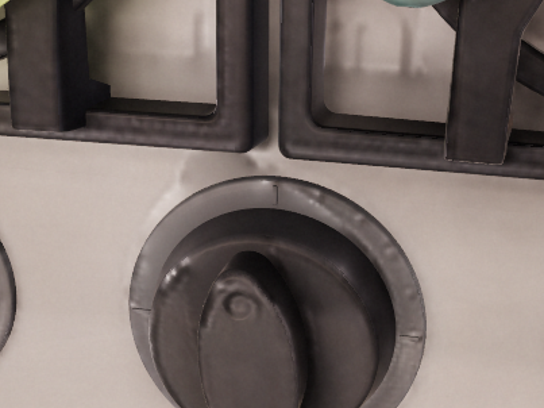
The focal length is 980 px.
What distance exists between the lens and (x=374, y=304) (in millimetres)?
178

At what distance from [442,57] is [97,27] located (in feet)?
0.21

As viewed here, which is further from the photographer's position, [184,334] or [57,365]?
[57,365]

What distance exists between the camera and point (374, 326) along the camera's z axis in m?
0.18

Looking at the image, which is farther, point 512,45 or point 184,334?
point 184,334

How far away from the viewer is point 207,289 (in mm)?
182

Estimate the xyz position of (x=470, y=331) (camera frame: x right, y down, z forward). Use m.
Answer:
(0.038, 0.025, 0.185)

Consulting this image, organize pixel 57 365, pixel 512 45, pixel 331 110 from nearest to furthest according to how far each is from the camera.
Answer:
pixel 512 45 → pixel 331 110 → pixel 57 365

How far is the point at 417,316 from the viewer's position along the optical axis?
185 mm

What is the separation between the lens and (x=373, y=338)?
0.582ft

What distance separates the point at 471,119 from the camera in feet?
0.50

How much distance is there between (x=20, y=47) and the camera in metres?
0.17

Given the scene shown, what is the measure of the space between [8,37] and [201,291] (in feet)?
0.18

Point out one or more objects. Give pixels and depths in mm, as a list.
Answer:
- knob (251,316): 170 mm

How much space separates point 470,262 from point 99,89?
0.248ft

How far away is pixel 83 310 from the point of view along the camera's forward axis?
8.01 inches

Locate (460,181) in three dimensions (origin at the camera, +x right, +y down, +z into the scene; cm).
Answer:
(3.5, -0.4, 17.6)
